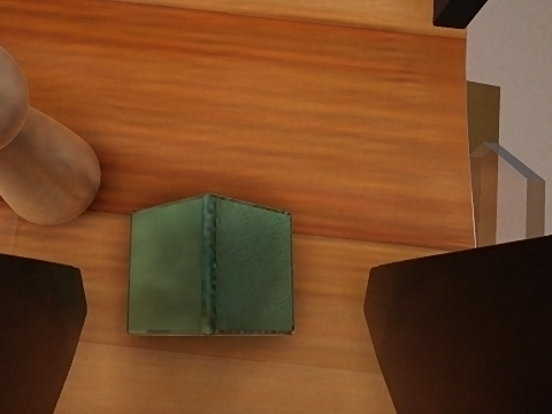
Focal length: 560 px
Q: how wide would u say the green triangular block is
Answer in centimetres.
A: Approximately 4.0 cm.
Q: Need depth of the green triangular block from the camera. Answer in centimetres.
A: Looks like 12.1 cm.
